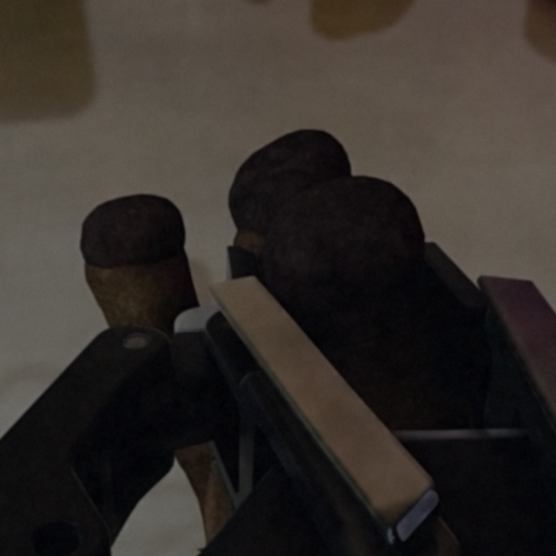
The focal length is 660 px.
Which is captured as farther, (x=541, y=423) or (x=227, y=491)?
(x=227, y=491)

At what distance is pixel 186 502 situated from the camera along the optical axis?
1.484ft

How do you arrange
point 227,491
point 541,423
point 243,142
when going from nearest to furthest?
1. point 541,423
2. point 227,491
3. point 243,142

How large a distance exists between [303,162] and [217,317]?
58 mm

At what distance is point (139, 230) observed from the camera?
17.9 centimetres

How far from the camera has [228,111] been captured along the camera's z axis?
0.349m

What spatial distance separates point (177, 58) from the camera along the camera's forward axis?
334mm

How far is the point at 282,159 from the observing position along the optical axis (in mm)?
167

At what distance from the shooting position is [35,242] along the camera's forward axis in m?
0.363

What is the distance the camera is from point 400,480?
0.076 metres

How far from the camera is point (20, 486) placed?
0.082 meters

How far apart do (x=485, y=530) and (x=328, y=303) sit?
0.173 feet

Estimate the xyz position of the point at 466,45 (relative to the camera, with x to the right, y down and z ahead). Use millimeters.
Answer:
(97, -122, 353)

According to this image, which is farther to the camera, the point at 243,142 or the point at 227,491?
the point at 243,142

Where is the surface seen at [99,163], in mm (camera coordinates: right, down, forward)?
(-98, -63, 350)

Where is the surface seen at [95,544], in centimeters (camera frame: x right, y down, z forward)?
(-2.1, 3.0, 7.5)

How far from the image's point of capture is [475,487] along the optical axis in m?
0.091

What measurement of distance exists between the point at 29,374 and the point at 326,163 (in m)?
0.295

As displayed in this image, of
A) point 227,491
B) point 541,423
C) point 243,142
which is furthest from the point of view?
point 243,142

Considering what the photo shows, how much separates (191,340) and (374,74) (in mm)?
264

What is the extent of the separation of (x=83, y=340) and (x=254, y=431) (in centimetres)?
31.4

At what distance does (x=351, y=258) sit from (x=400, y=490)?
5.7 centimetres
